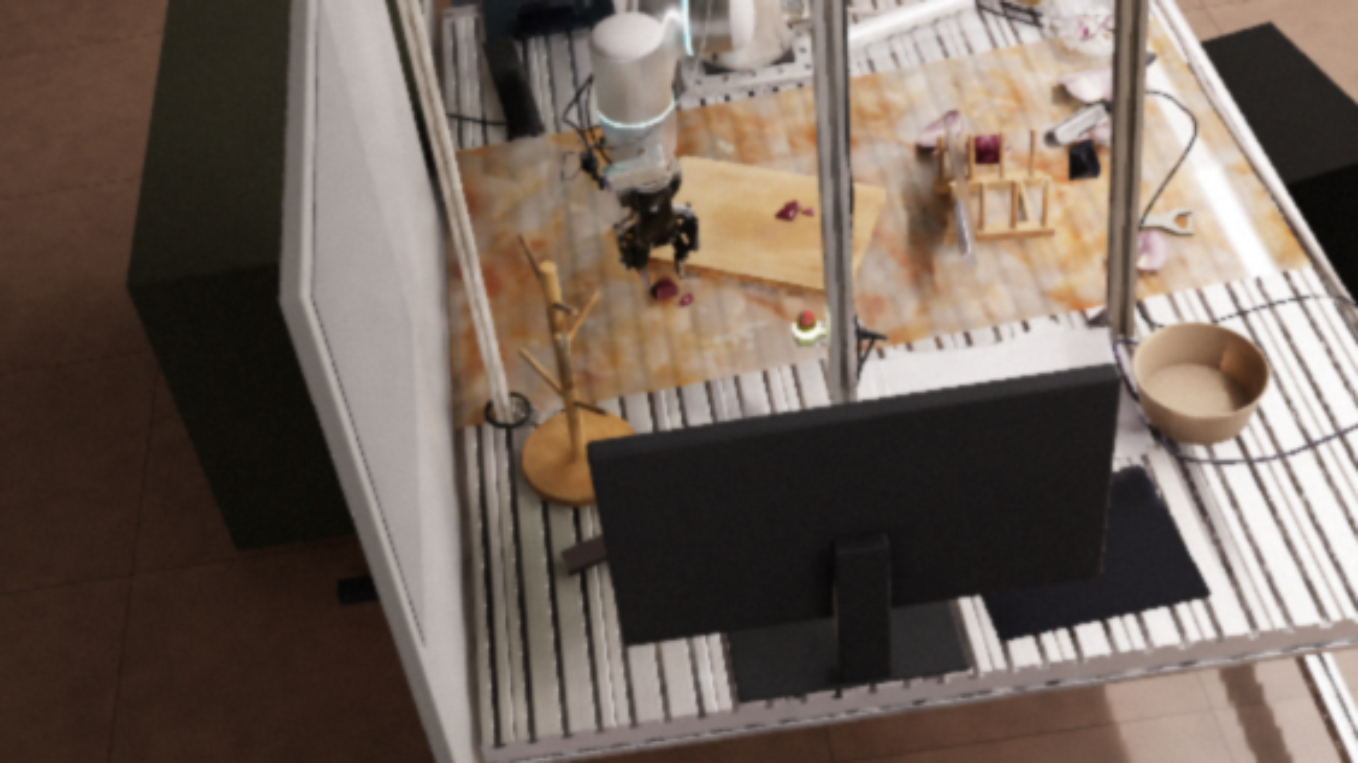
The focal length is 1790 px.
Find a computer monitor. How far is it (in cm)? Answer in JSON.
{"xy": [923, 489], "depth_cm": 187.4}
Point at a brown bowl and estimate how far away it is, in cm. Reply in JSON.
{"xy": [1207, 391], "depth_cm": 231.6}
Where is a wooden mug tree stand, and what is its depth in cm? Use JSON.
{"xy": [564, 475], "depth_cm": 234.9}
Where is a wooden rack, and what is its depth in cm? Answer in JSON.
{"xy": [1034, 174], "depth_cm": 264.1}
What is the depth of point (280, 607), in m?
3.235
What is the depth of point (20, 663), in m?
3.228
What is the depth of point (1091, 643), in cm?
207.3
